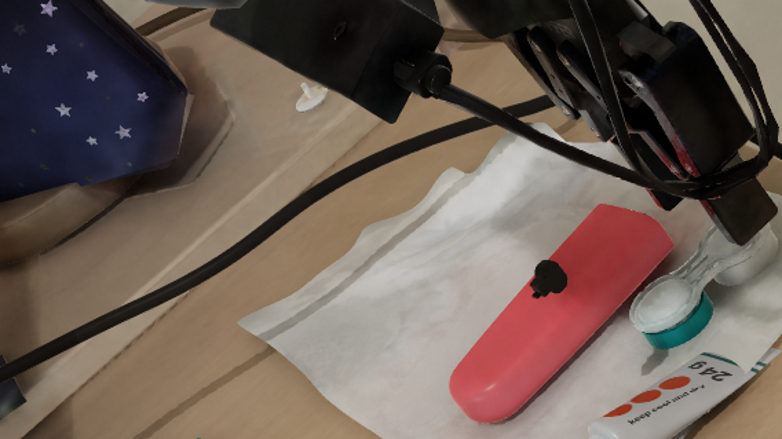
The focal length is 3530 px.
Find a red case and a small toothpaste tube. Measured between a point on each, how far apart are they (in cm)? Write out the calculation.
Red case: pixel (530, 346), depth ≈ 138.2 cm
Small toothpaste tube: pixel (651, 430), depth ≈ 130.9 cm
Gap across the image ≈ 5.6 cm
Depth gap = 138.2 - 130.9 = 7.3 cm
Straight-line distance = √(gap across the image² + depth gap²) = √(5.6² + 7.3²) = 9.2 cm
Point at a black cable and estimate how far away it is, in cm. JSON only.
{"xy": [73, 341], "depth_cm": 144.3}
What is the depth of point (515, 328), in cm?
139.4
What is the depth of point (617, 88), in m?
1.302
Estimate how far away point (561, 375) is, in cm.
139.2
